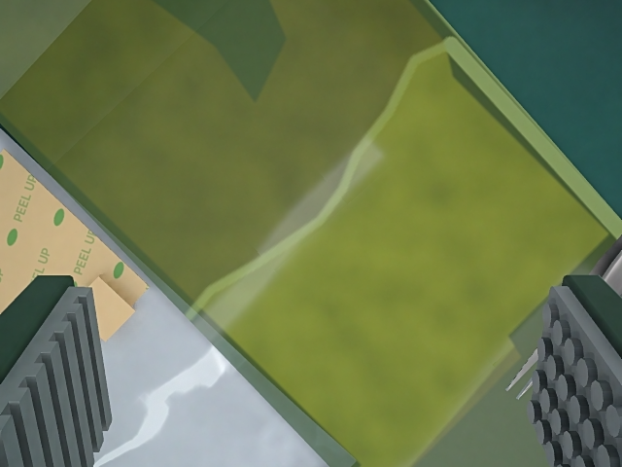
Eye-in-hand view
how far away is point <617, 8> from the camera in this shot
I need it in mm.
It's roughly 220 mm from the lens.
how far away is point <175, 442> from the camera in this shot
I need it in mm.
It's roughly 233 mm from the lens.
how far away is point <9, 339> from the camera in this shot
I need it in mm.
It's roughly 73 mm from the lens.
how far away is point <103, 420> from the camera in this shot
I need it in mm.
It's roughly 92 mm from the lens.
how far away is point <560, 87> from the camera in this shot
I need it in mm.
It's roughly 223 mm from the lens.
